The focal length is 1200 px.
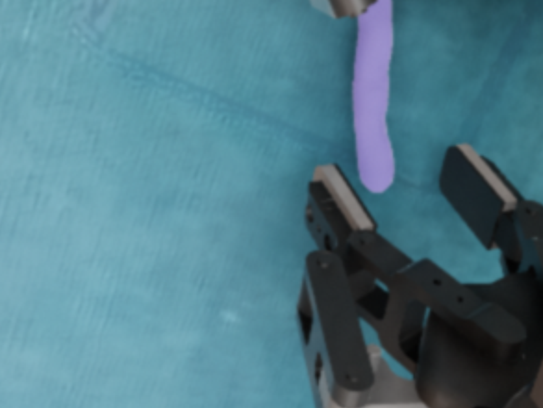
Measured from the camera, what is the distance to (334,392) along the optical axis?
34.3 cm

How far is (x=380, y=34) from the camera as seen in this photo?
0.433m

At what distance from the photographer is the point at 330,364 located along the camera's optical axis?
1.135 feet

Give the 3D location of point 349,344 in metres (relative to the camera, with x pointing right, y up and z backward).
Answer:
(0.023, -0.041, -0.353)

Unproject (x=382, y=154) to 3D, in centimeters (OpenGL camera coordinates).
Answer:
(4.1, 1.8, -44.0)

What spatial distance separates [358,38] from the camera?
43.8 cm

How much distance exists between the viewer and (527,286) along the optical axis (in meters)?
0.384

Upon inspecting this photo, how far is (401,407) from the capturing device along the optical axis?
0.349 meters

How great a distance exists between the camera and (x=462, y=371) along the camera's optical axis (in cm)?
35.1

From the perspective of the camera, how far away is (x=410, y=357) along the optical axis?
0.386m

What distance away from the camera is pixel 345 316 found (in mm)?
362

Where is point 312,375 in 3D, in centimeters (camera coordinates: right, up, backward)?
(1.3, -5.2, -36.9)
